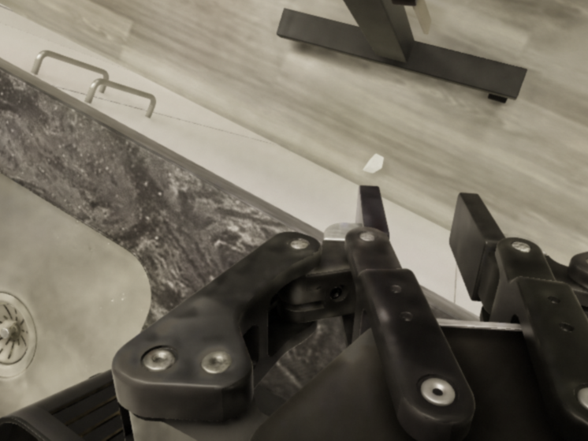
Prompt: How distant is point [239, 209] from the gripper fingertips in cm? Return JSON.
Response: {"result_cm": 21.9}

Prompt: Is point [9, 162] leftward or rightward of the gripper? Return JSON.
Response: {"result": "left"}

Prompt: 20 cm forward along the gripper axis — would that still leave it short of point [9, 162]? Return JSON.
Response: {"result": true}

